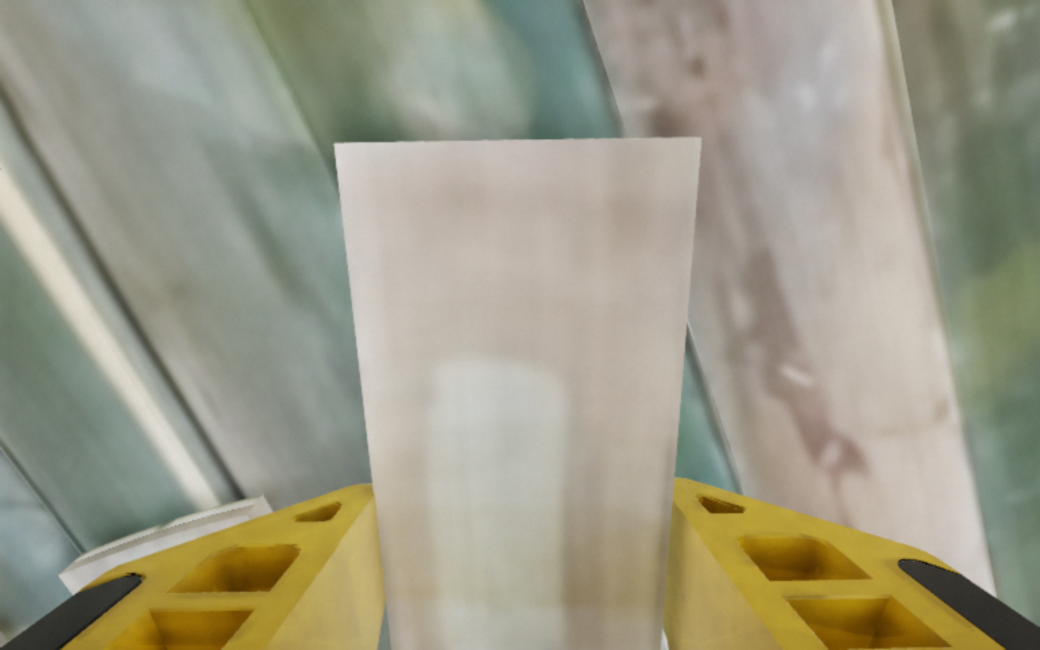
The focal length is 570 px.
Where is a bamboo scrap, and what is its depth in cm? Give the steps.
Position in the image: (578, 343)
Endpoints: (362, 398), (680, 393)
Size in the image = sqrt((680 - 362)^2 + (398 - 393)^2) = 318 px
True size: about 4.4 cm
Distance = focal length * true size / size in the image = 570 * 4.4 / 318 = 7.9 cm
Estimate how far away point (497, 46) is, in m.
0.099
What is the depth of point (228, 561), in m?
0.071
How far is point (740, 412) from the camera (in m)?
0.120
